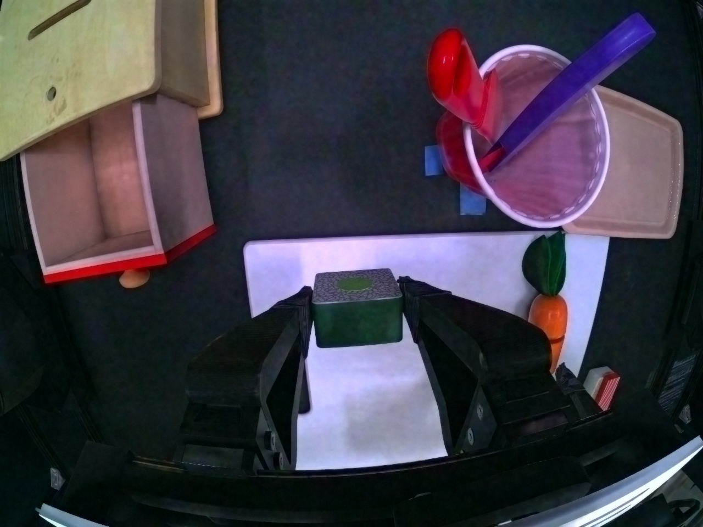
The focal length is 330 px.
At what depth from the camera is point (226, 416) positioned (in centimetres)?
6.7

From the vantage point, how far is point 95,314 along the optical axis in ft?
0.887

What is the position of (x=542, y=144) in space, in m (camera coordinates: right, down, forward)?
(0.138, -0.086, 0.201)

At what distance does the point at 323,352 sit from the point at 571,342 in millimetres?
272

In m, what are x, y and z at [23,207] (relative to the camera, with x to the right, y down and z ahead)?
(-0.356, -0.061, 0.230)

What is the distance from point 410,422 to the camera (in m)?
0.319

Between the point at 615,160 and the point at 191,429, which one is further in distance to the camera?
the point at 615,160

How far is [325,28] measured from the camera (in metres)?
0.214

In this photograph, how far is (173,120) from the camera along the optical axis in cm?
17.8

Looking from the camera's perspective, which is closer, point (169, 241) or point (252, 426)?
point (252, 426)

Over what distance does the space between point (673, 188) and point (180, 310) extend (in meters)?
0.570

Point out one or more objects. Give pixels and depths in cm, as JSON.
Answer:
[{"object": "purple utensil", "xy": [609, 48], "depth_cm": 9.6}, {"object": "orange toy carrot", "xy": [546, 311], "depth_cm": 25.4}, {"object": "toy sushi", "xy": [604, 394], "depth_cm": 30.4}, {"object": "red utensil", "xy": [451, 56], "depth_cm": 7.3}]

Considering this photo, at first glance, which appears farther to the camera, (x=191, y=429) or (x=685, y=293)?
(x=685, y=293)

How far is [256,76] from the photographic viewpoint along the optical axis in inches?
8.75

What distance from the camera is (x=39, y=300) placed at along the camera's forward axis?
215 mm

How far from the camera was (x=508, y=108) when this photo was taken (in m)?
0.211

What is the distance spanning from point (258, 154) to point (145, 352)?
0.228m

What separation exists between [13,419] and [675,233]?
3.307ft
